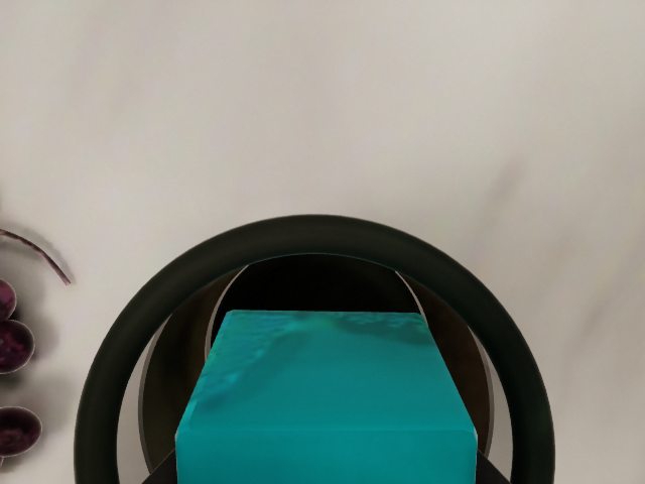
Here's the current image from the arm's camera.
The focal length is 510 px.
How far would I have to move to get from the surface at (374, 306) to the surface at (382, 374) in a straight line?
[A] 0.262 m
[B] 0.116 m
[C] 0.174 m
B
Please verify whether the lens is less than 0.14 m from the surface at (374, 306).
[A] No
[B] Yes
A
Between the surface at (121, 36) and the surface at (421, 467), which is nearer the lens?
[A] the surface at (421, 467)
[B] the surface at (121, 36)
A
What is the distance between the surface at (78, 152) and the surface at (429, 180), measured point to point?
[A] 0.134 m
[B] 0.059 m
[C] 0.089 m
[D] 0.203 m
A
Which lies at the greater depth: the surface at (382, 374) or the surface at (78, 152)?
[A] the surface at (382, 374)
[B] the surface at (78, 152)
B
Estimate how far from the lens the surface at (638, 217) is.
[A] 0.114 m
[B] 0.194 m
B
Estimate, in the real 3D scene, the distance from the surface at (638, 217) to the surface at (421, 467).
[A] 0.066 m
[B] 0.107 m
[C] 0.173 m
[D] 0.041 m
C
